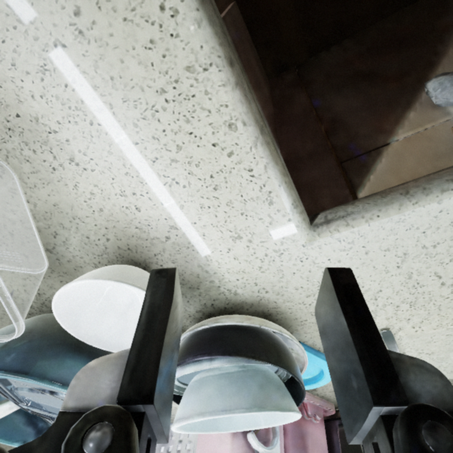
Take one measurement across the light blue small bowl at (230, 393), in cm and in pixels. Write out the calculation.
True span ≈ 12.3 cm
Edge pixels: (179, 403), (290, 393)
Span in the image = √((290 − 179)² + (403 − 393)²) = 111 px
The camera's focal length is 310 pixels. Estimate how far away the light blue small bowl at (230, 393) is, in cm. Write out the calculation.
Depth = focal length × true span / span in the image = 310 × 12.3 / 111 = 34.4 cm
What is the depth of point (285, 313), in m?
0.384
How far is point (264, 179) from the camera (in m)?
0.266
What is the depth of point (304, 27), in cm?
91.2
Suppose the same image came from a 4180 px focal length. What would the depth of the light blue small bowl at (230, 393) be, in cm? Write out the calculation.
Depth = focal length × true span / span in the image = 4180 × 12.3 / 111 = 463.2 cm
